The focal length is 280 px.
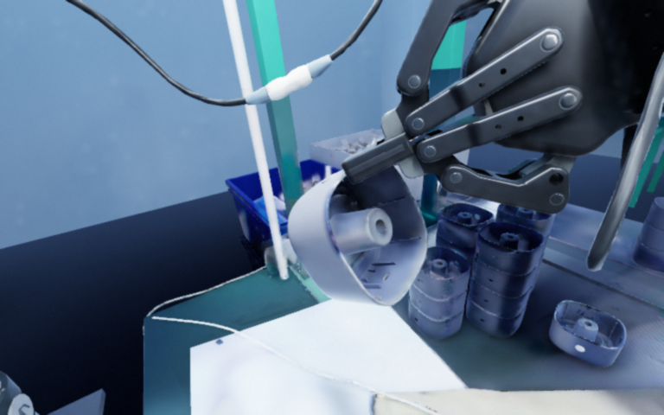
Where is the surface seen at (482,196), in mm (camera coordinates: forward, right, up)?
(141, 76, 5)

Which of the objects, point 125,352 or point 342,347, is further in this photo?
point 125,352

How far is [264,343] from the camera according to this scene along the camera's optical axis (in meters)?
0.480

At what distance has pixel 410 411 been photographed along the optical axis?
14.32 inches

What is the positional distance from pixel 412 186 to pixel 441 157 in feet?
2.940

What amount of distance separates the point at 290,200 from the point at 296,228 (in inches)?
16.81

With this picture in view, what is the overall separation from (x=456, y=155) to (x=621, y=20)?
1.091 m

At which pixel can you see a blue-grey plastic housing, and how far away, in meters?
(363, 249), 0.176 meters

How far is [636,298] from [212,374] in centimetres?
74.8

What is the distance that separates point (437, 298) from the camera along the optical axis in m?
0.433

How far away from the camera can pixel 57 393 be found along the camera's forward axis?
1.223 meters

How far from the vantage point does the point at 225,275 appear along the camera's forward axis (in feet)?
6.205

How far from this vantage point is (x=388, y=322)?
0.498 meters

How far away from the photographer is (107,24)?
20.4 centimetres

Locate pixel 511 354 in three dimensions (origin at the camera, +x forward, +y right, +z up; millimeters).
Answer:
(437, 281, -229)

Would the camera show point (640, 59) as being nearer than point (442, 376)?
Yes

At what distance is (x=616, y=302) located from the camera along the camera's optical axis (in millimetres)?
511

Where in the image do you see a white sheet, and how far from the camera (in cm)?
[309,337], 48.4 cm

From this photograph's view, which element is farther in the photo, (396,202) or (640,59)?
(396,202)
